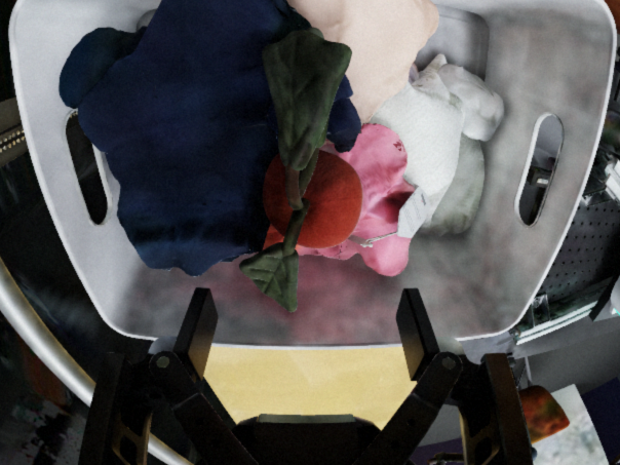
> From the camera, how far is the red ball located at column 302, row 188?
19.8 cm
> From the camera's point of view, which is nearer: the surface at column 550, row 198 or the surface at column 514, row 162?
The surface at column 550, row 198
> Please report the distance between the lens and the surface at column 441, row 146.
22.8 cm
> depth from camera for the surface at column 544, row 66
16.9 cm
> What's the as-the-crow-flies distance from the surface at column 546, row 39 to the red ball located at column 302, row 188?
23.7 cm
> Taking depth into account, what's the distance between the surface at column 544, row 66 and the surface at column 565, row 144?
6.9 cm
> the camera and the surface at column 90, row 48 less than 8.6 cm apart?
No
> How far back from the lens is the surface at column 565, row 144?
16.5 cm
